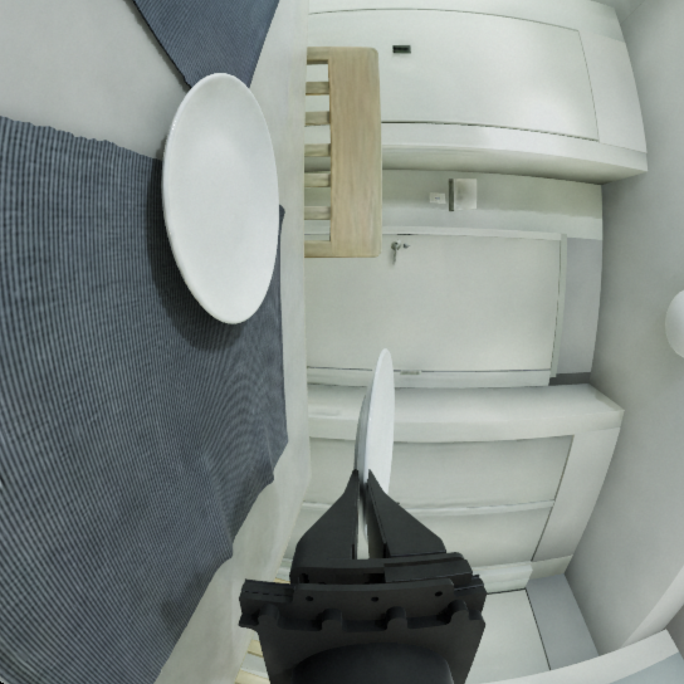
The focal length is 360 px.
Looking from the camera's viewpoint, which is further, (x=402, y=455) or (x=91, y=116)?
(x=402, y=455)

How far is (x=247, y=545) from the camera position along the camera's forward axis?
1.142 ft

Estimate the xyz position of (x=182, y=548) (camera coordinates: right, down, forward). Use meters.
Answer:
(-0.116, 0.157, 0.219)

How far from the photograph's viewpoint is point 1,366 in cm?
9.2

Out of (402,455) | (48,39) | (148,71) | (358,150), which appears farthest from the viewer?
(402,455)

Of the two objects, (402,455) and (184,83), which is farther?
(402,455)

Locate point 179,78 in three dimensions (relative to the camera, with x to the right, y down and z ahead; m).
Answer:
(-0.113, -0.174, 0.177)

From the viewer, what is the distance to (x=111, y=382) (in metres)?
0.159

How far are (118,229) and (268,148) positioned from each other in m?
0.202

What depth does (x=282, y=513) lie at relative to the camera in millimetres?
485

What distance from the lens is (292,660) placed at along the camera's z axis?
0.295ft

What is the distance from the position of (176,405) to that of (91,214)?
13.7 centimetres

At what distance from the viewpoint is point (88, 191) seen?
12.8cm

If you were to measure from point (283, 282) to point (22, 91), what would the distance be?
0.396m

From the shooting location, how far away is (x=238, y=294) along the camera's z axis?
0.929 feet

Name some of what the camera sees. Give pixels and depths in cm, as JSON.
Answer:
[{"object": "large white plate", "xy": [213, 201], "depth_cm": 24.3}, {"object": "chair", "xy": [357, 84], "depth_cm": 53.9}]

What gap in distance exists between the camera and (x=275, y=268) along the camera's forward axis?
424 mm

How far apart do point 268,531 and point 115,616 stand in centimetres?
30.2
